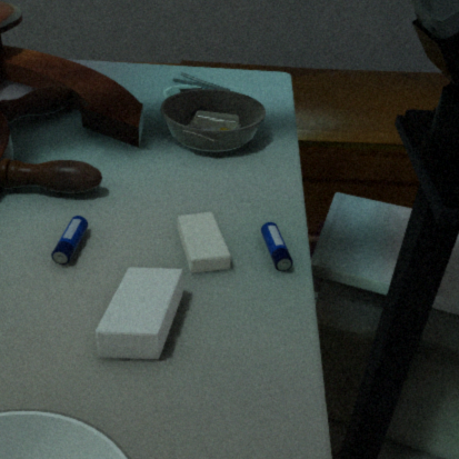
Find the real distance, not the image one, between the white charger located at <120, 333> and the blue battery located at <277, 256>. 144 mm or so.
Of the two, the white charger located at <120, 333> and the blue battery located at <277, 256>, which is closest to the camera? The white charger is nearer.
What width must the gripper clear to close on the white charger located at <120, 333>? 44 mm
Measure how far the round container located at <231, 101> and the small blue battery located at <61, 252> are from each other. My estimate is 309 mm.
